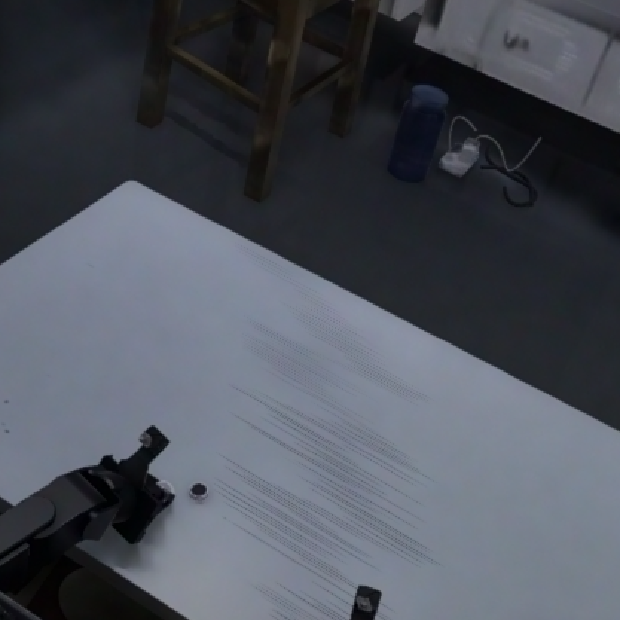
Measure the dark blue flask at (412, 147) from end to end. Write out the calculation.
True size ≈ 28.9 cm
Edge pixels: (401, 181), (433, 86)
Apparent size = sqrt((433 - 401)^2 + (181 - 86)^2) = 100 px
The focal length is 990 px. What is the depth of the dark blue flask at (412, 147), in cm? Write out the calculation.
Depth = focal length * true size / apparent size = 990 * 28.9 / 100 = 286.1 cm
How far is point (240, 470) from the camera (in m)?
1.41
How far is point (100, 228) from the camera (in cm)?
175.4
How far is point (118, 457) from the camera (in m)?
1.38
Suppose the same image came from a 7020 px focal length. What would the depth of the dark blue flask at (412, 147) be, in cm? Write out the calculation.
Depth = focal length * true size / apparent size = 7020 * 28.9 / 100 = 2028.8 cm
